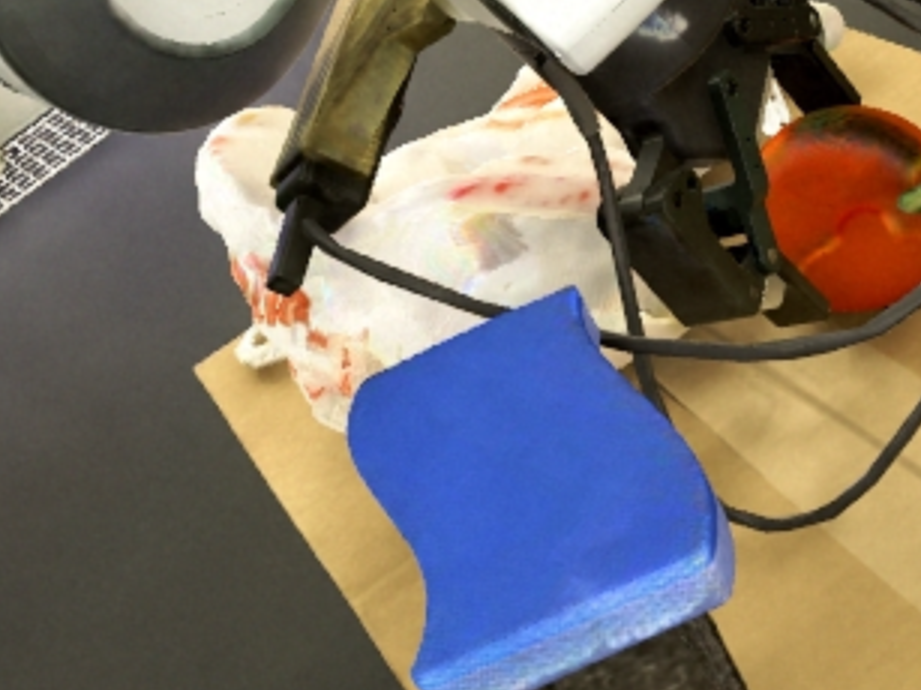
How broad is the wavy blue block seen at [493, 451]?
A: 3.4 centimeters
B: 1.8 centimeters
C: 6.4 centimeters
C

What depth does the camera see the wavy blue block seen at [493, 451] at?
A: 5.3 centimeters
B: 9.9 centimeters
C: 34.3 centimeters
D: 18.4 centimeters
C

